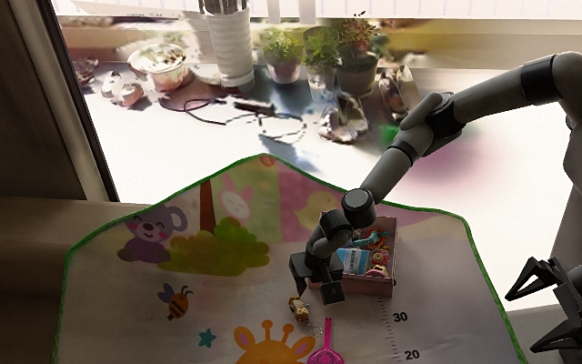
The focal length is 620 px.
- Please report the distance between the lens and the pink box at <385, 291>.
- Around 1.45 metres.
- I need to know if the round tapered tub at <166, 75> is closer than 2 metres to the camera. Answer yes or no.
- No.
- For the surface at <511, 101> and the potted plant at <359, 65>, which is farther from the camera?
- The potted plant at <359, 65>.
- Report the depth value at the tall white vase at <236, 58>.
- Around 2.98 metres.
